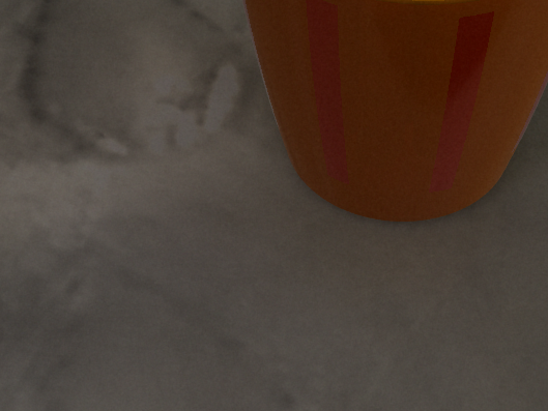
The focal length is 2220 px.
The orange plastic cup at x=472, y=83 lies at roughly 44 centimeters from the camera.
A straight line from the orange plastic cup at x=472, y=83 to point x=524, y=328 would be 6 centimeters long.
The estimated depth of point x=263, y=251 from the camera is 48 centimeters.
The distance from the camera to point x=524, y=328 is 47 centimeters.
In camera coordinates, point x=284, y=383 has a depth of 46 centimeters.
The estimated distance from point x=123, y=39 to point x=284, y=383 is 11 centimeters.
